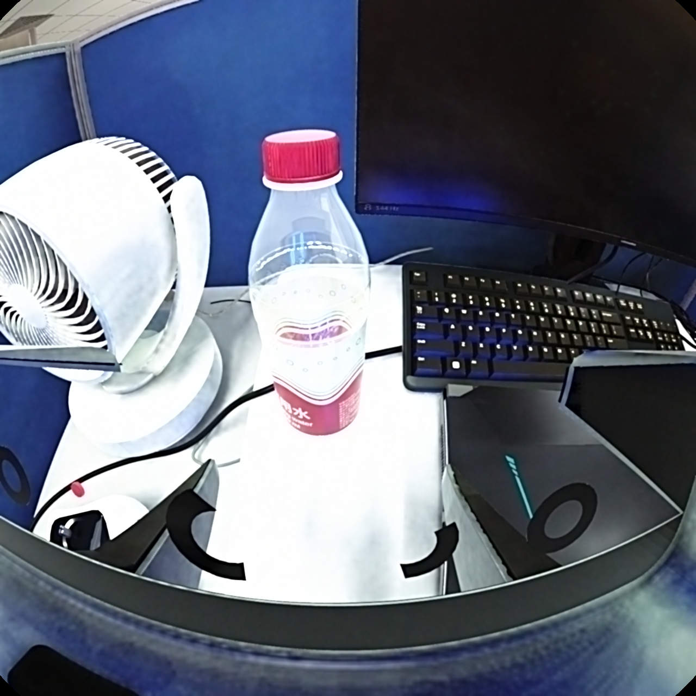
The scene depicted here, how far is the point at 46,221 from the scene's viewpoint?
0.129m

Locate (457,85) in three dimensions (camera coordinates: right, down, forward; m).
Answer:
(0.080, -0.194, 0.179)

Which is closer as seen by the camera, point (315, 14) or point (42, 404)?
point (315, 14)

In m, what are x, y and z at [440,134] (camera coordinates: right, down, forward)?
(0.072, -0.165, 0.211)

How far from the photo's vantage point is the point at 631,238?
10.15 inches

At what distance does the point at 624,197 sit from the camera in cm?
22.5

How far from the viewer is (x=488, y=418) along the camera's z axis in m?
0.245

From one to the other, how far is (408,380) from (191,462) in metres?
0.238

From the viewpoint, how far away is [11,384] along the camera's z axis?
0.229m

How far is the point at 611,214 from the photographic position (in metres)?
0.242

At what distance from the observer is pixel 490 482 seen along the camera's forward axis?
21.0 centimetres

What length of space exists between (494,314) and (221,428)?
31.9 centimetres

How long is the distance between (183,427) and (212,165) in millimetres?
330

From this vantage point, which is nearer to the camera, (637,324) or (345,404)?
(345,404)

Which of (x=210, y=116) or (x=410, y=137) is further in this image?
(x=210, y=116)

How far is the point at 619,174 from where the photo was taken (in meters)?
0.209

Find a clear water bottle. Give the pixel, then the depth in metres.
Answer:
(317,335), 0.157 metres

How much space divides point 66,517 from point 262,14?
555 millimetres
